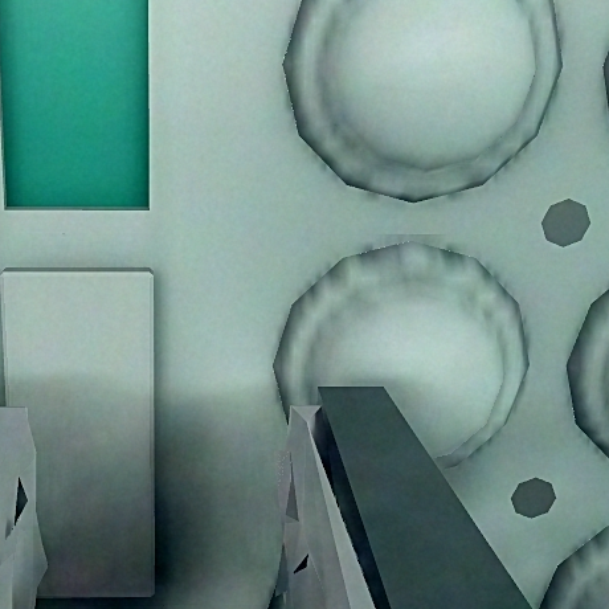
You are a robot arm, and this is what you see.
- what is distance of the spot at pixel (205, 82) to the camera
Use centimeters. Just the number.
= 7.3
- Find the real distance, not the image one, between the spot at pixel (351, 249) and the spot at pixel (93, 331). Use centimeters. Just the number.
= 2.1
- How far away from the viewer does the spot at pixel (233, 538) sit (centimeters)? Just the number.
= 8.5
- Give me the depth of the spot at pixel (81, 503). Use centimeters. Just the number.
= 8.1
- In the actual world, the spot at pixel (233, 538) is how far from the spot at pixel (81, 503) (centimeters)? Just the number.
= 1.3
